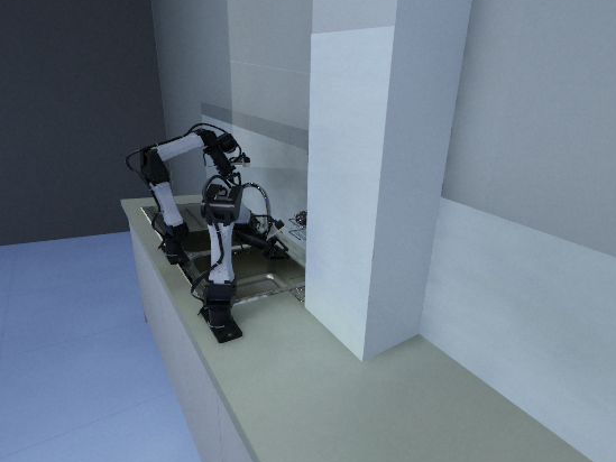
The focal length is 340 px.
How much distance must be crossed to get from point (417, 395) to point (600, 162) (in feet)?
2.445

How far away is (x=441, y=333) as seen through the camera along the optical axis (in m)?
1.035

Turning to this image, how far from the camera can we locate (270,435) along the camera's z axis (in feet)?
2.749

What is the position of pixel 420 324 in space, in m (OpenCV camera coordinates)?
(0.406, 0.331, 1.128)

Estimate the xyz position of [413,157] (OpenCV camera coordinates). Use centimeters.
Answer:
(29.0, -19.4, 86.1)

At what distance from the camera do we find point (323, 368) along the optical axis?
3.354ft

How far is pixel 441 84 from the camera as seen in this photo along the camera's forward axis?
2.703 ft

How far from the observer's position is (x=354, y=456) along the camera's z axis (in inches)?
29.72

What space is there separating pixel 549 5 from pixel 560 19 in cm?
4.5

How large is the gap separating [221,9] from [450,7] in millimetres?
1926

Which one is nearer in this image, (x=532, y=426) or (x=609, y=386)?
(x=609, y=386)

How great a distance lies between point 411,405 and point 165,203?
1.269 meters

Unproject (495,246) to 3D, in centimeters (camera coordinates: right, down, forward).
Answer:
(50.8, 4.2, 80.8)

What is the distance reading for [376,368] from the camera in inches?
39.37

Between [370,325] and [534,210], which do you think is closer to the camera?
[534,210]

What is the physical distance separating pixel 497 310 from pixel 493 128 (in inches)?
19.36

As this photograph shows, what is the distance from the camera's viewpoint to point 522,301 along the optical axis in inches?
29.70

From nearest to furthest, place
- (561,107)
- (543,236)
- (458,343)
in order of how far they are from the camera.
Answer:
(561,107)
(543,236)
(458,343)

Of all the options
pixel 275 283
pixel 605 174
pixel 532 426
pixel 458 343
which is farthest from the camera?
pixel 275 283

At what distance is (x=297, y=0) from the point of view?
5.042 feet

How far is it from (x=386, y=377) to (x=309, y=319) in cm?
37.9

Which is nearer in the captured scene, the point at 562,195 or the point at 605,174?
the point at 605,174

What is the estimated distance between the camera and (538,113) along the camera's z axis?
26.12 inches
